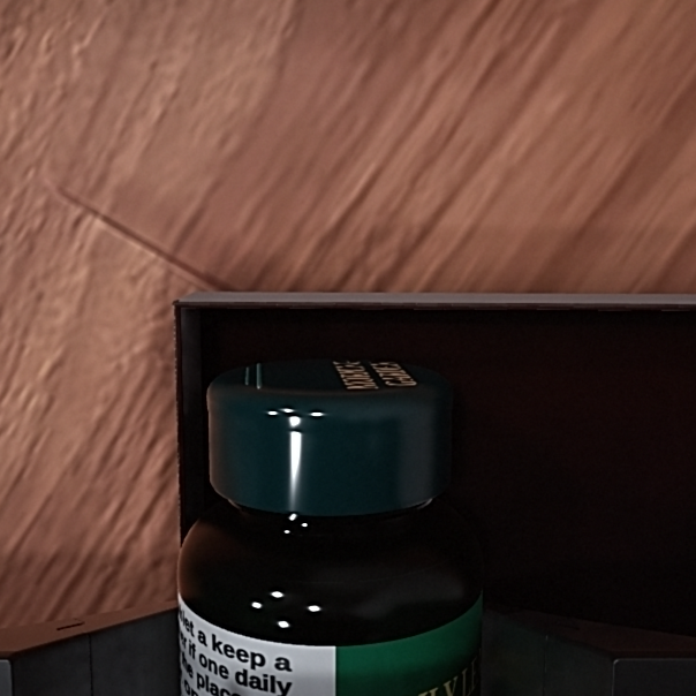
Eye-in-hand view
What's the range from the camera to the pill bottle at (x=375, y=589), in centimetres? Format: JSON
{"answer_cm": 11.9}
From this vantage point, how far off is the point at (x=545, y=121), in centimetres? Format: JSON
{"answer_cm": 17.6}
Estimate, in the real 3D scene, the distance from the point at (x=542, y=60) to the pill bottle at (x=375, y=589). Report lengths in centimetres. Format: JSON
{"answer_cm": 11.2}
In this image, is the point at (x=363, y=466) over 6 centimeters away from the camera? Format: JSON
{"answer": true}
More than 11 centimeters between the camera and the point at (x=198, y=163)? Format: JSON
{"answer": true}
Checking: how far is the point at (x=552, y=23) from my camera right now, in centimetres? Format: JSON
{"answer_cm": 17.4}
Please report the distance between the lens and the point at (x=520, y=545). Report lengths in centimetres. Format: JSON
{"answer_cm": 16.9}
